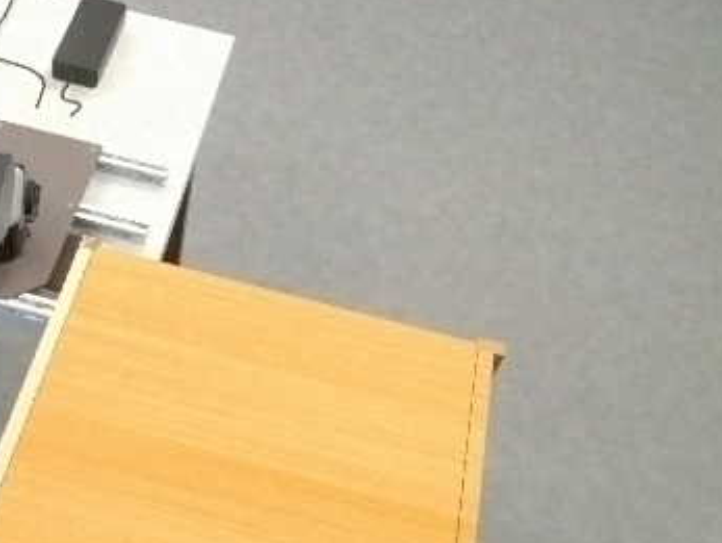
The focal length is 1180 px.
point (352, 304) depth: 208 centimetres
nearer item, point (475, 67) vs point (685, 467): point (685, 467)
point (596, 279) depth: 223 centimetres
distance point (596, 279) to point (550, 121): 40 centimetres
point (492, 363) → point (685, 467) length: 137 centimetres
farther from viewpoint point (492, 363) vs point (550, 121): point (550, 121)
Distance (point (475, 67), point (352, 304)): 71 centimetres
